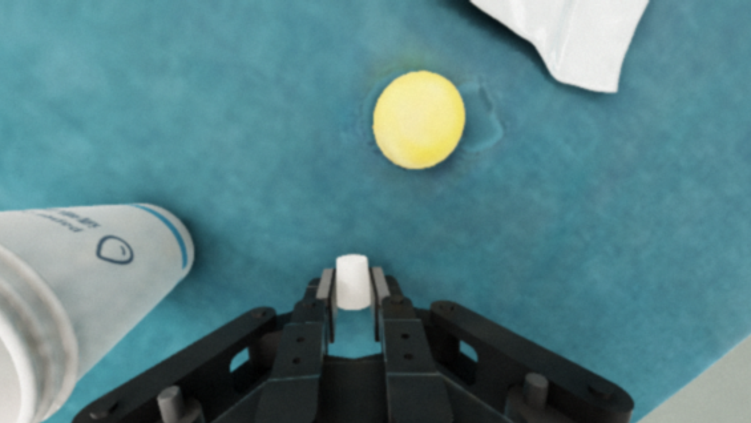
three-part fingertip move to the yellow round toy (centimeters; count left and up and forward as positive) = [-2, 8, 1]
